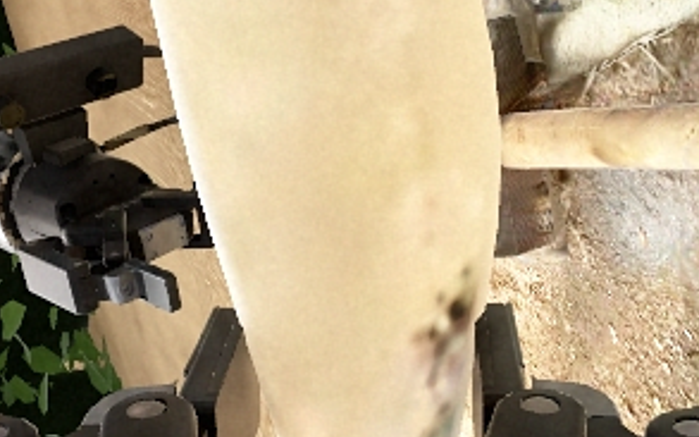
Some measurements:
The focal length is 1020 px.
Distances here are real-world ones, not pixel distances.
[INFO] distance between the point at (456, 318) and the point at (528, 94): 64.2 centimetres.
[INFO] depth at the point at (363, 132): 13.8 centimetres.
[INFO] nearest pick (the point at (91, 48), the point at (239, 254)): The point at (239, 254).
[INFO] the point at (523, 163) compared to the point at (485, 151), nearer: The point at (485, 151).
[INFO] the point at (528, 94) observed depth: 77.6 centimetres.
